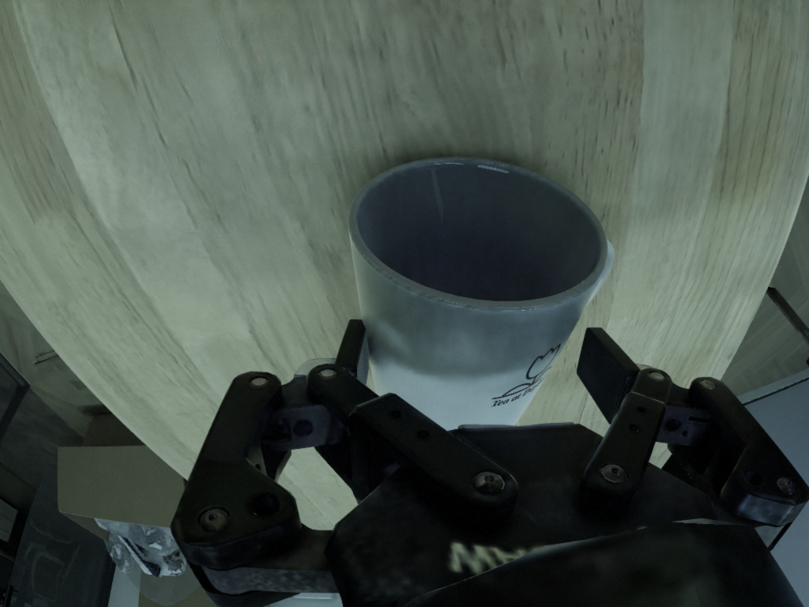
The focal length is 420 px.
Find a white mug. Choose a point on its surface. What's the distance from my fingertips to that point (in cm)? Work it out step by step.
Where the fingertips would meet: at (474, 332), depth ~ 17.0 cm
White mug: at (494, 260), depth ~ 18.4 cm
Ahead = object depth - fingertip depth = 18.4 - 17.0 = 1.4 cm
Right of the fingertips ~ 1.1 cm
Down from the fingertips ~ -3.1 cm
Distance = sqrt(ahead**2 + right**2 + down**2) = sqrt(1.4**2 + 1.1**2 + (-3.1)**2) = 3.6 cm
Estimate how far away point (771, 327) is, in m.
1.323
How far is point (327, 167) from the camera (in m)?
0.160
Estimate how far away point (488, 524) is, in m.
0.066
